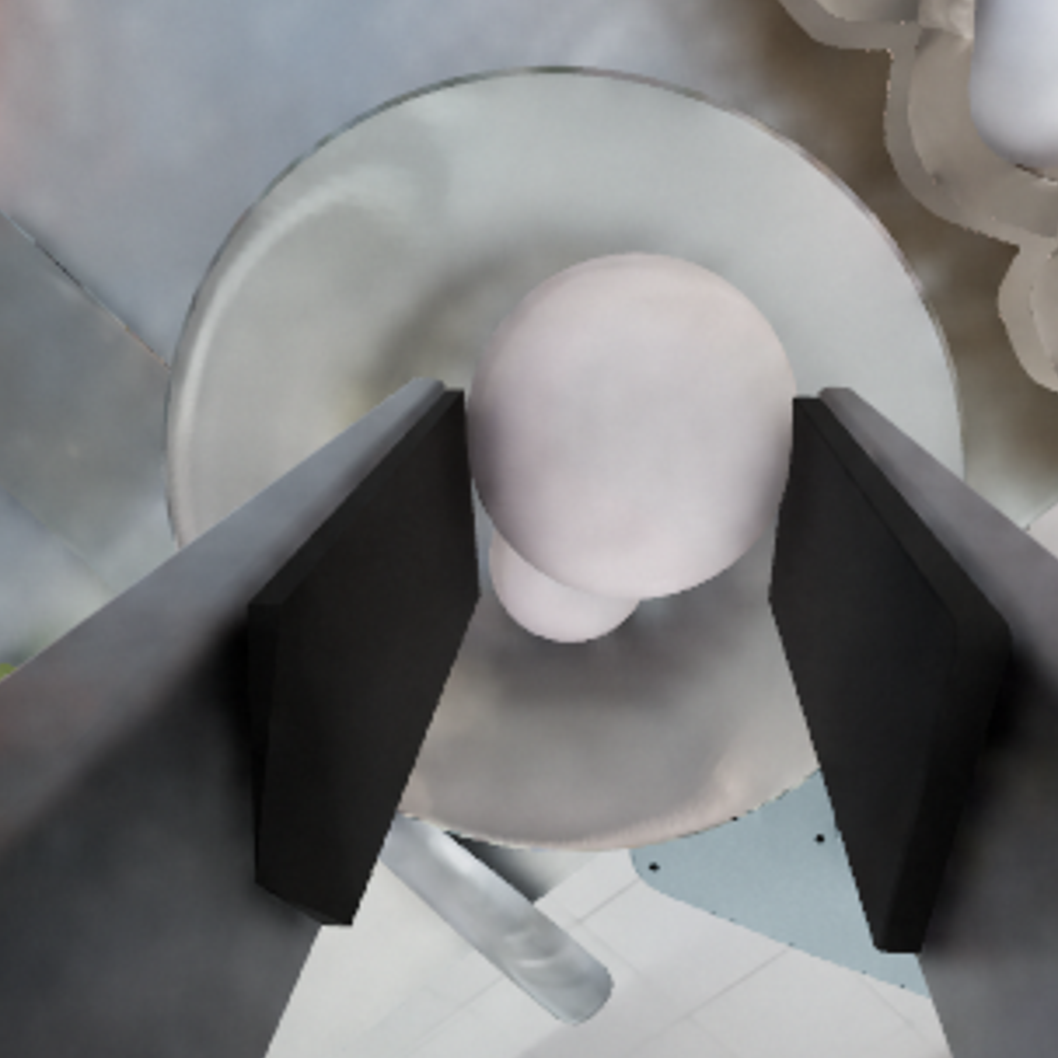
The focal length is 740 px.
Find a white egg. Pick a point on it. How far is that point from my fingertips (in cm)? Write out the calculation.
Where the fingertips would meet: pixel (628, 499), depth ≈ 9.4 cm
White egg: pixel (640, 399), depth ≈ 7.5 cm
Forward = object depth - fingertip depth = 7.5 - 9.4 = -1.9 cm
Right of the fingertips ≈ 0.1 cm
Down from the fingertips ≈ -0.9 cm
Total distance = √(forward² + right² + down²) = √((-1.9)² + 0.1² + (-0.9)²) = 2.1 cm
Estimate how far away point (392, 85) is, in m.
0.202
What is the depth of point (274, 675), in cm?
4.3
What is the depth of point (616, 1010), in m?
1.427
